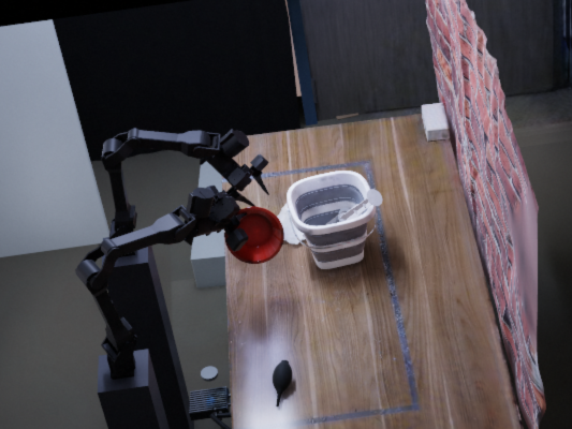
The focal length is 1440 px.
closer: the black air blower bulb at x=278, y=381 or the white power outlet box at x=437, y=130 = the black air blower bulb
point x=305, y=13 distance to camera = 18.9 feet
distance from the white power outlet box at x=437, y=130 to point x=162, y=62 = 5.4 feet
